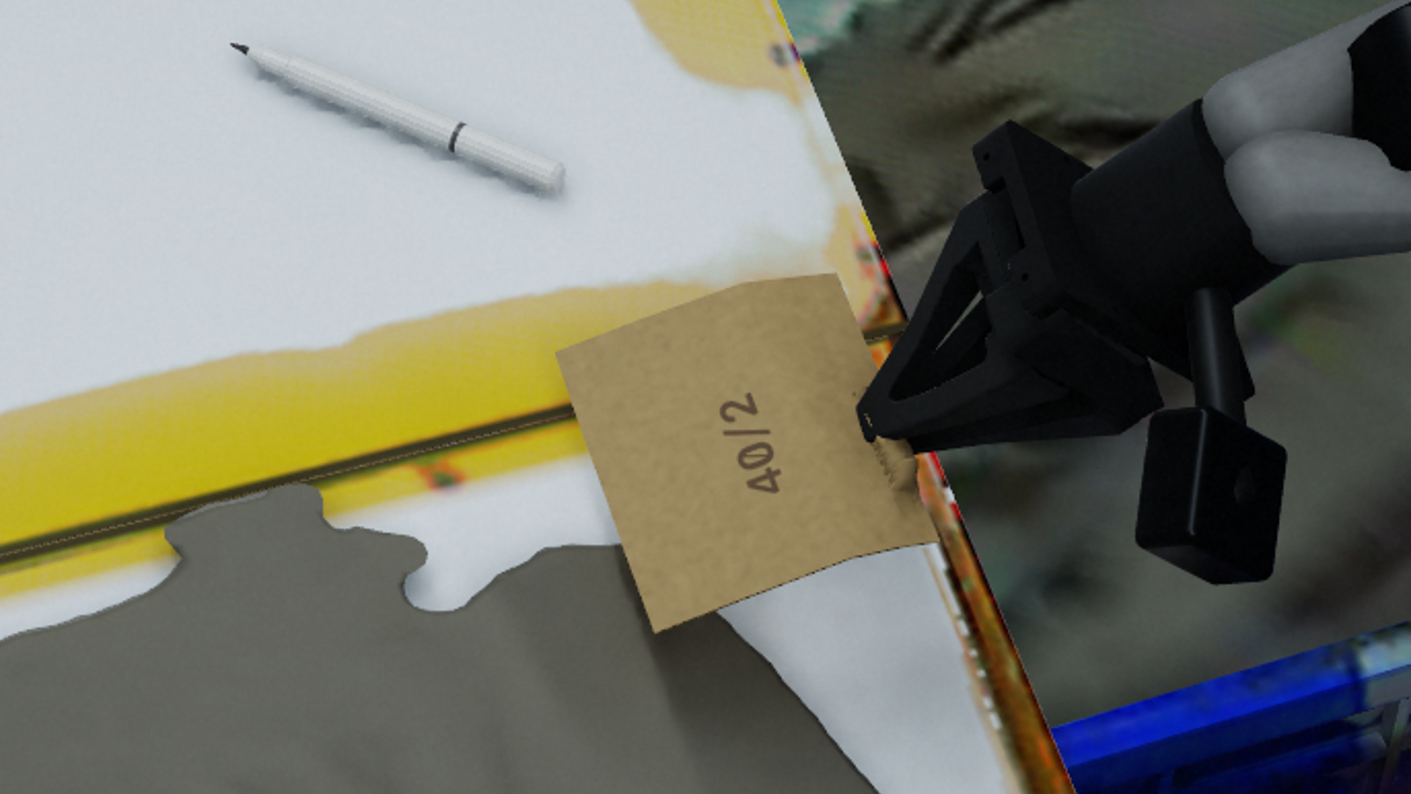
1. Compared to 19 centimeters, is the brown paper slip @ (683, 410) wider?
No.
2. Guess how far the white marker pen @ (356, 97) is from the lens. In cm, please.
169
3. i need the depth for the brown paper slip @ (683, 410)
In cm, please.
153
